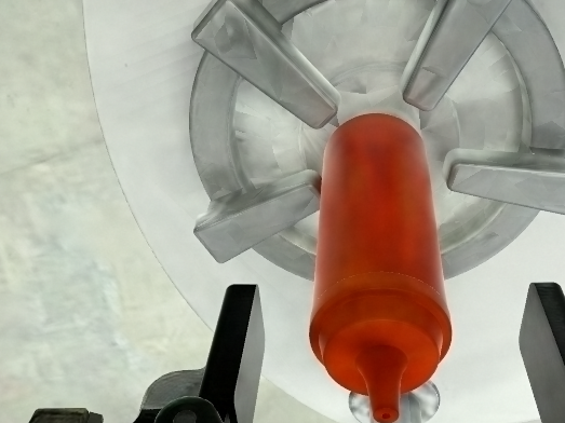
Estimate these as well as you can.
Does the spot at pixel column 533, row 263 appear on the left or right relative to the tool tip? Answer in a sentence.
To grasp the spot at pixel column 533, row 263, the jaws have to slide right.
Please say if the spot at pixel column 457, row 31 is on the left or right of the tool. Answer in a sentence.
The lateral correction needed for the spot at pixel column 457, row 31 is to the right.
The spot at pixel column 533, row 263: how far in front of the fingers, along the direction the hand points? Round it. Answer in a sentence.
The forward offset of the spot at pixel column 533, row 263 from the gripper's fingertips along the gripper's pointing direction is 0.08 metres.
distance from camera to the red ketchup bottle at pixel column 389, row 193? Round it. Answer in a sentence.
The red ketchup bottle lies at roughly 0.17 metres from the camera.
